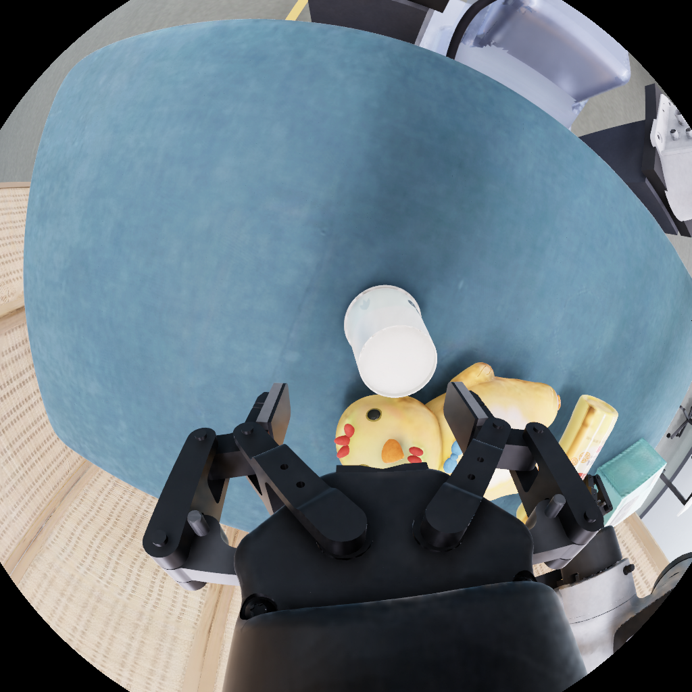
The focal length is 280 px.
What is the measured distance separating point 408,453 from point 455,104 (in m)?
0.31

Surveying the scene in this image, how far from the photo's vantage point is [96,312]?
0.820ft

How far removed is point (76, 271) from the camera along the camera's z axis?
229mm

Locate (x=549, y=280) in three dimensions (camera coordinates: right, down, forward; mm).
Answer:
(218, -70, 240)

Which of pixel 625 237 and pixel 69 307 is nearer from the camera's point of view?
pixel 625 237

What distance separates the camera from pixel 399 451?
19.1cm

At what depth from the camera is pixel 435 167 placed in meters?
0.20

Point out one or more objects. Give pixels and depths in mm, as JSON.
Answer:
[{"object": "yellow bottle", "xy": [589, 436], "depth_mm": 218}, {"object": "paper cup", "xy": [382, 348], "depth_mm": 180}]

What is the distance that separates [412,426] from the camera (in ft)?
0.68

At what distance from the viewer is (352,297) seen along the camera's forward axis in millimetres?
250

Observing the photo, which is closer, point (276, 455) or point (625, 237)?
point (276, 455)

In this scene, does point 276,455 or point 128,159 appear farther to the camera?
point 128,159

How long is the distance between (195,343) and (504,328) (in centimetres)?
32.2

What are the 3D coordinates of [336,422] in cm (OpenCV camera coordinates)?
(-1.0, 8.4, 30.0)

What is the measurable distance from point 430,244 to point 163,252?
0.26 metres

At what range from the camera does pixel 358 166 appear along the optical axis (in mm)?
207

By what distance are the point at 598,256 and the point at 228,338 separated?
430 millimetres

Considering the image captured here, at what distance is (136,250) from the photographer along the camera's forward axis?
0.744 feet
